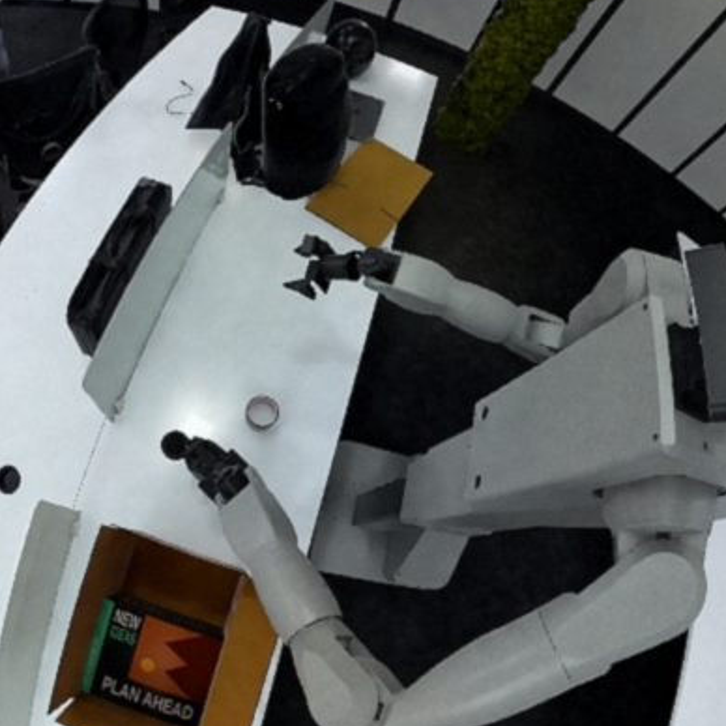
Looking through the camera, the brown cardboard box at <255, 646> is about 2.5 feet away.
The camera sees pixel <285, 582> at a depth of 2.1 feet.
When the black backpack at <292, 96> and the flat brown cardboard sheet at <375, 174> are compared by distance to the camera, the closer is the black backpack.
